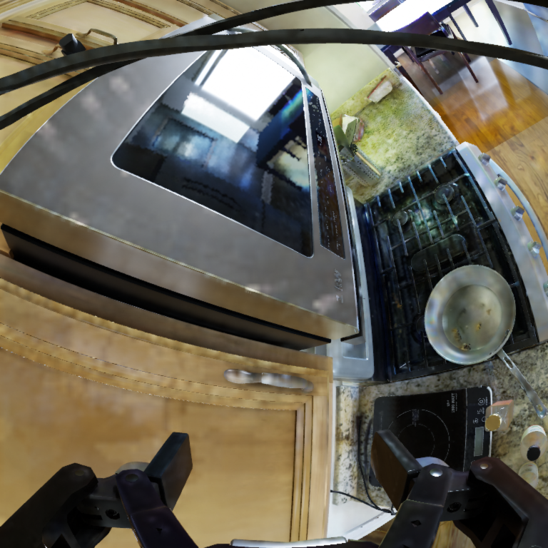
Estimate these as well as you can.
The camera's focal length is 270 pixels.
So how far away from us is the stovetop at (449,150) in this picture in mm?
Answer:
792 millimetres
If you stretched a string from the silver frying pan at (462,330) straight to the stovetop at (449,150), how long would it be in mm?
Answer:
673 millimetres
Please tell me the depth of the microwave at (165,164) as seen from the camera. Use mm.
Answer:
211 millimetres
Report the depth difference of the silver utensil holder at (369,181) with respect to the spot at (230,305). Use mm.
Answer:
854 millimetres
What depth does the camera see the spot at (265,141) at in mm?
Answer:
324 millimetres
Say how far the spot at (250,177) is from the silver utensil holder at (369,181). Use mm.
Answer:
995 millimetres
